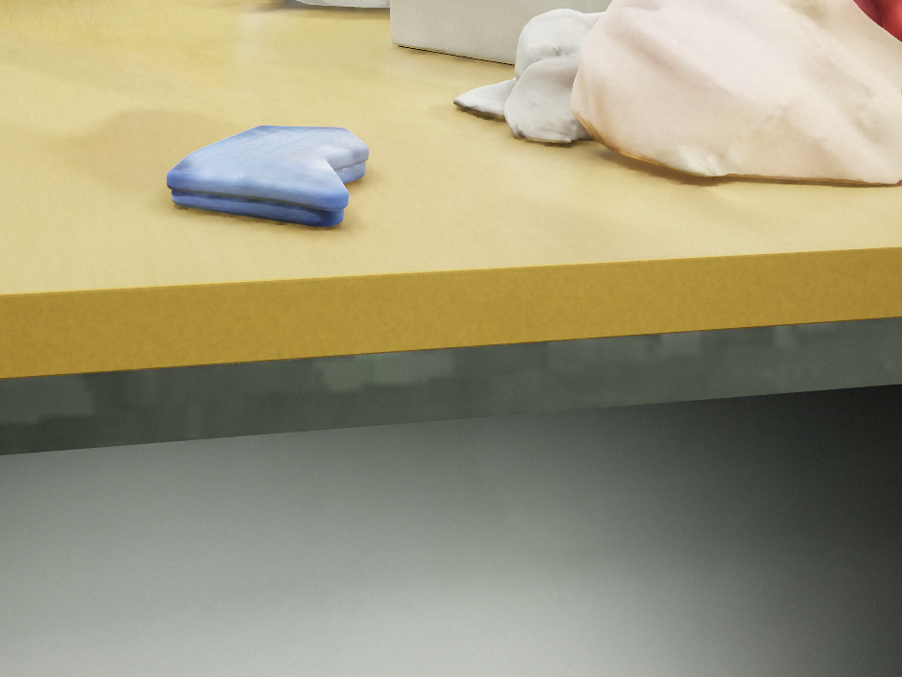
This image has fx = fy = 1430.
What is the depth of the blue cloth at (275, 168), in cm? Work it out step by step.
Actual span ≈ 7.7 cm
Endpoints: (185, 155), (353, 180)
Span in the image = √((353 − 185)² + (180 − 155)²) = 170 px
Depth = focal length × actual span / span in the image = 1430 × 7.7 / 170 = 64.8 cm
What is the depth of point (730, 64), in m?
0.700
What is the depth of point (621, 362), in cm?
59.9
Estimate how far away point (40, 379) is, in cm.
53.4
